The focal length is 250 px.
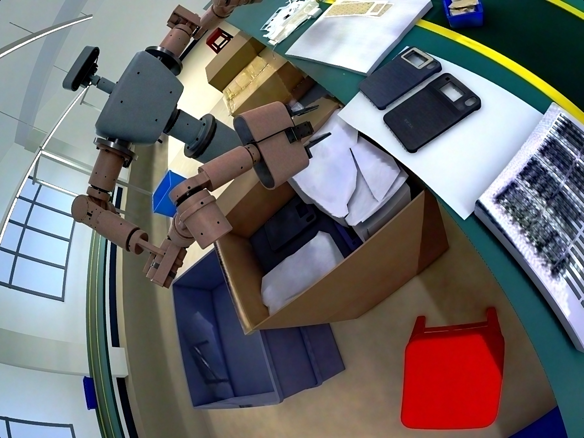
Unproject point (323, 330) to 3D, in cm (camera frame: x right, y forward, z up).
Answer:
(15.4, 112.9, -54.0)

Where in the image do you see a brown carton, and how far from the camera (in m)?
(432,252), 0.861 m

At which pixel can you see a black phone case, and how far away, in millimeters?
(437, 114), 421 millimeters

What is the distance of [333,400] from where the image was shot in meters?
1.047

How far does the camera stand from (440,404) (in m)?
0.461

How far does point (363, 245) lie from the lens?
496 mm

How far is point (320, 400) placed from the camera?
1085mm

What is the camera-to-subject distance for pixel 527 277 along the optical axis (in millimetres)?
266

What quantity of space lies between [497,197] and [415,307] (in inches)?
32.96

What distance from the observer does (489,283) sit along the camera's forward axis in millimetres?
798

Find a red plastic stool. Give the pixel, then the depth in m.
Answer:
(462, 386), 0.446 m

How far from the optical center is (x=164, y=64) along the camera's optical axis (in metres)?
0.661

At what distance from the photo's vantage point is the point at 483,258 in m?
0.325

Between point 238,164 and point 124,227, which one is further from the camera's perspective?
point 124,227

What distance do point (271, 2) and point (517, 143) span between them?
5.684ft

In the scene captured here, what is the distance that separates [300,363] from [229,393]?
577 millimetres

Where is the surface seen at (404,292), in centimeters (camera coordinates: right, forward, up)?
(50.9, 103.1, -33.3)

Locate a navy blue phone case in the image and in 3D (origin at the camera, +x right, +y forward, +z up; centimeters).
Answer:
[382,87], at (21.8, 52.4, 31.9)

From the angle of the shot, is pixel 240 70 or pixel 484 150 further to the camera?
pixel 240 70

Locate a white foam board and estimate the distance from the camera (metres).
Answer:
[365, 46], 0.591 metres

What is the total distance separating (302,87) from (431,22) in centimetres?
105.1

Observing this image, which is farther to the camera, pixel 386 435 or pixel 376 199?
pixel 386 435
